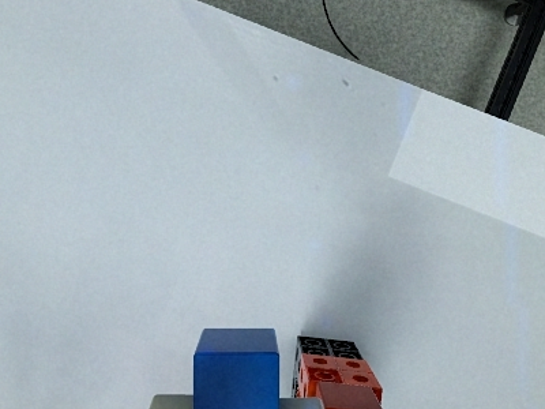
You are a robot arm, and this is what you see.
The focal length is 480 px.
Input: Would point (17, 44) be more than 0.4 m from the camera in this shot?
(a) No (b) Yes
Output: (a) No
